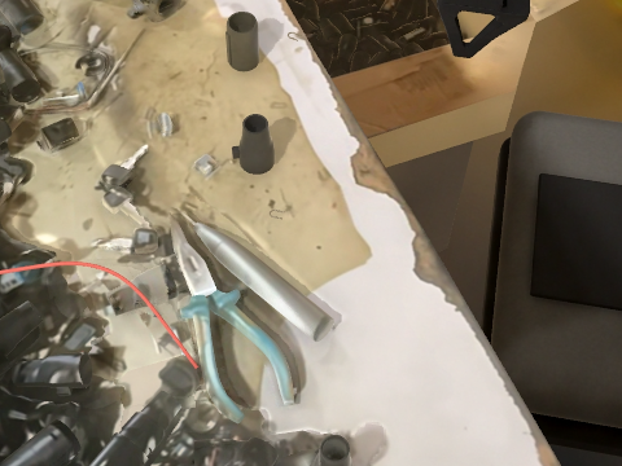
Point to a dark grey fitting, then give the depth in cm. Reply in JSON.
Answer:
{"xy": [262, 154], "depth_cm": 72.5}

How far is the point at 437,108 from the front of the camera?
3.600 ft

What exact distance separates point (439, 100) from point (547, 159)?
433 mm

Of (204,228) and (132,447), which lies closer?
(132,447)

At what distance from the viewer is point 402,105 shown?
1.105 metres

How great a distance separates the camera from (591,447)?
1.385 metres

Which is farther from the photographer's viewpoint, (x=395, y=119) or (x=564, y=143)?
(x=564, y=143)

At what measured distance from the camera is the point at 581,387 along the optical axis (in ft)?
4.288

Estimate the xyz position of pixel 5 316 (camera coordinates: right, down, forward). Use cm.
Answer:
(-19.2, 5.3, 64.8)

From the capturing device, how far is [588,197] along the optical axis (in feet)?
4.746

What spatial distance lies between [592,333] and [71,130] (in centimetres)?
82.9

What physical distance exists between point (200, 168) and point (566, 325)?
75.1 cm

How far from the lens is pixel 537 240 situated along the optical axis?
4.621 feet

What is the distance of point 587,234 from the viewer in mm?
1414

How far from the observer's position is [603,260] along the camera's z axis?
4.568 ft

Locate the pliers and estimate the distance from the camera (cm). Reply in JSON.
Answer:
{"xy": [222, 303], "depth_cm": 67.1}

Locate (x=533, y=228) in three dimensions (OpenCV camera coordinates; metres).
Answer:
(0.304, -0.006, 1.427)

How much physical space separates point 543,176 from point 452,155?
0.152m
